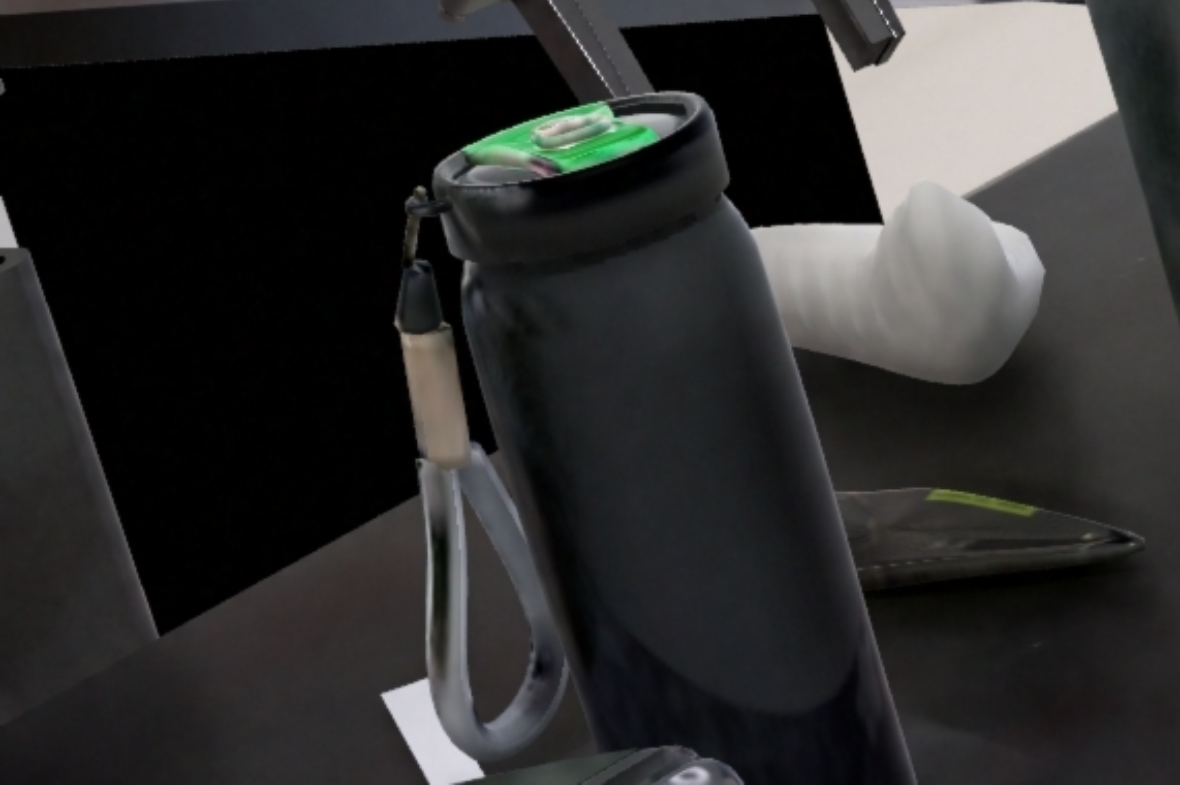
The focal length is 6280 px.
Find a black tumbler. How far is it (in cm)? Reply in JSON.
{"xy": [670, 500], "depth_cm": 139.1}
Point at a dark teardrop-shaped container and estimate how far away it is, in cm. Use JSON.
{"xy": [933, 542], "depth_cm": 164.1}
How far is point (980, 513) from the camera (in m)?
1.646
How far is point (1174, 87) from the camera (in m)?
1.559
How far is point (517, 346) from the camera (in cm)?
138.7
